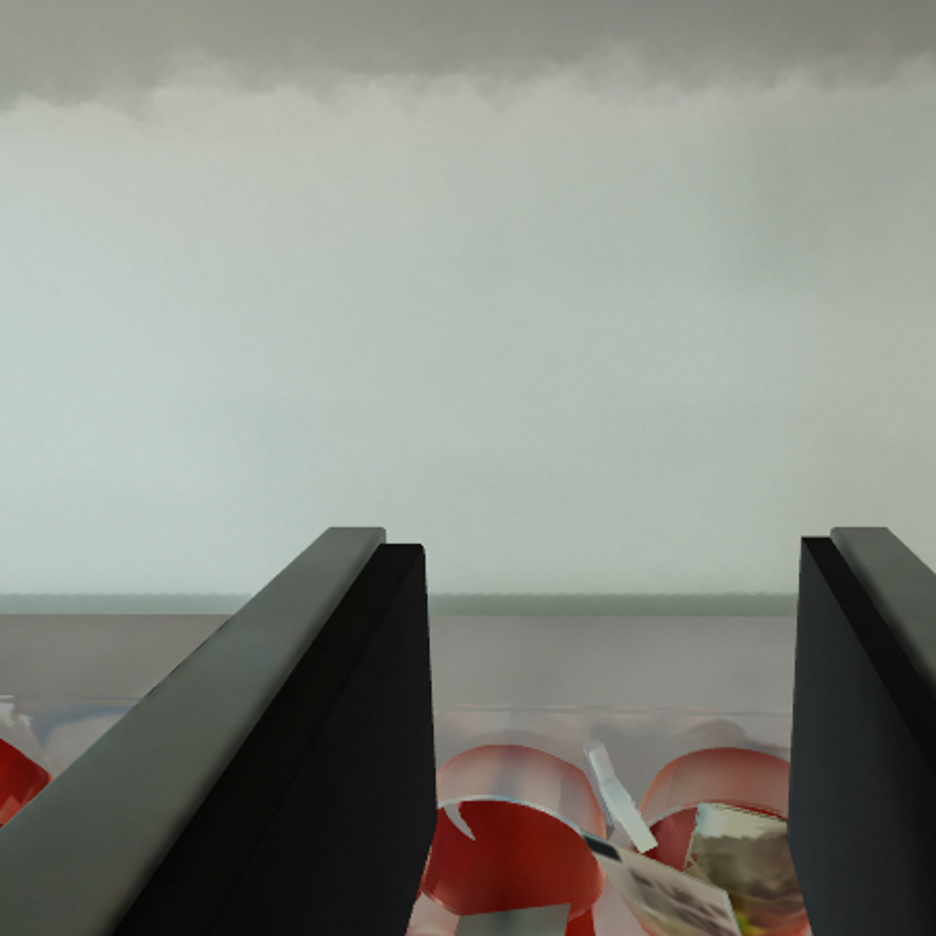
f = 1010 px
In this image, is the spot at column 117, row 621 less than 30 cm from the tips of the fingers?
Yes.
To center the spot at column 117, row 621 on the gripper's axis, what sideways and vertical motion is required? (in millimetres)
left: 86 and down: 36
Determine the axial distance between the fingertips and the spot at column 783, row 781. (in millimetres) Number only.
58
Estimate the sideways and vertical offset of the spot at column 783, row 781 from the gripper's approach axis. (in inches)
right: 0.9 and down: 1.7
